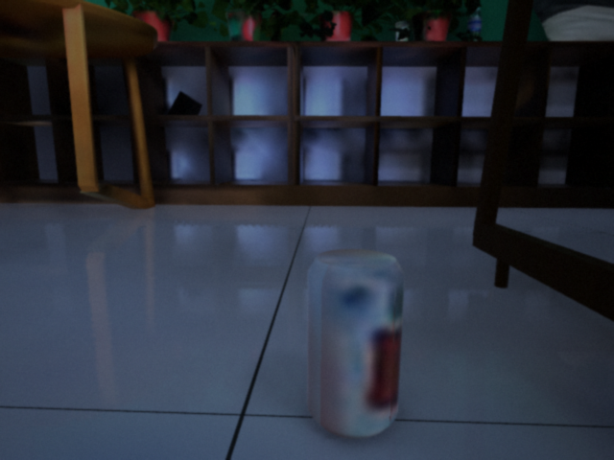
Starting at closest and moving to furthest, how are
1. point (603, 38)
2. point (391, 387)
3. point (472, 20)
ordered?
point (391, 387) < point (603, 38) < point (472, 20)

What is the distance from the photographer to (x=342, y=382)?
0.244m

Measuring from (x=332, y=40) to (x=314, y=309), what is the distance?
1.581 metres

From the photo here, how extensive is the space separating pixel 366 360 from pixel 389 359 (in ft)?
0.060

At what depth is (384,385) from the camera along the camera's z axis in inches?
9.73

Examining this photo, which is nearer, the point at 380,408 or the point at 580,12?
the point at 380,408

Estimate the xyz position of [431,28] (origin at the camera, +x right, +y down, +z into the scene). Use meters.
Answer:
(0.514, -0.836, 1.581)

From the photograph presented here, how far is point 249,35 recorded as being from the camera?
1.592 metres

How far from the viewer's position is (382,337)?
0.240 m

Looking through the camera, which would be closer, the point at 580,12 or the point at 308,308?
the point at 308,308

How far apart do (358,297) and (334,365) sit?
4.9 centimetres

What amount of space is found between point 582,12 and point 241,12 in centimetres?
139.9

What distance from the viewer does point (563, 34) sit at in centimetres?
155.2

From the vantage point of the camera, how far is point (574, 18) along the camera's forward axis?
1.565 m

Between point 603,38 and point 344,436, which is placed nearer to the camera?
point 344,436

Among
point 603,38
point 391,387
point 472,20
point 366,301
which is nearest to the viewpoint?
point 366,301

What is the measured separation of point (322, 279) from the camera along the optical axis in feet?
0.791

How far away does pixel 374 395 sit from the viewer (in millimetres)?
245

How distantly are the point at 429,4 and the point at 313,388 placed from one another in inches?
73.15

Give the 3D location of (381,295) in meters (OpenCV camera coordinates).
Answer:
(0.046, 0.040, 0.234)

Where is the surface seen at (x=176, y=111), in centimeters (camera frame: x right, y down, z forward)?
(-59.6, -53.9, 174.0)

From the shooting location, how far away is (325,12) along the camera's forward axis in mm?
1522

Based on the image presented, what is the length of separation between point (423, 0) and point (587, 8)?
0.701 metres
